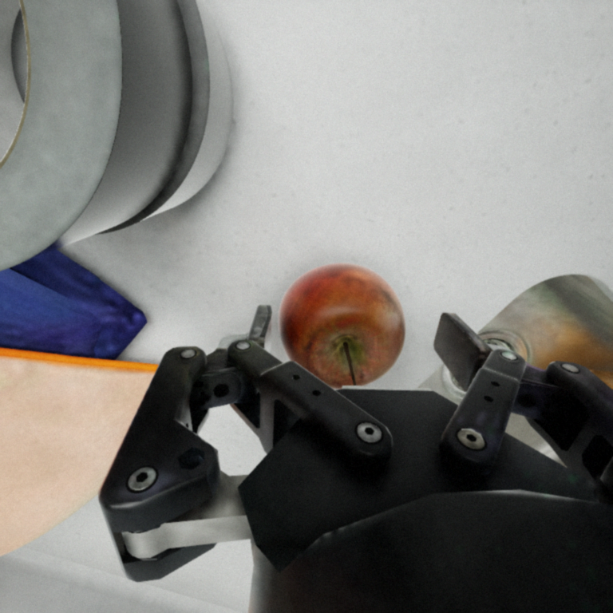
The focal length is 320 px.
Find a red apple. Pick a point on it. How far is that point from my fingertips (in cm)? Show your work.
Where the fingertips would meet: pixel (351, 313), depth: about 17.6 cm
Red apple: pixel (342, 319), depth: about 14.1 cm
Forward = object depth - fingertip depth = 14.1 - 17.6 = -3.5 cm
Right of the fingertips: about -0.9 cm
Down from the fingertips: about 0.2 cm
Straight-line distance = sqrt(forward^2 + right^2 + down^2) = sqrt((-3.5)^2 + (-0.9)^2 + 0.2^2) = 3.6 cm
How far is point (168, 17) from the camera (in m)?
0.084
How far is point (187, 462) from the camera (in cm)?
7.5
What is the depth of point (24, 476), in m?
0.179
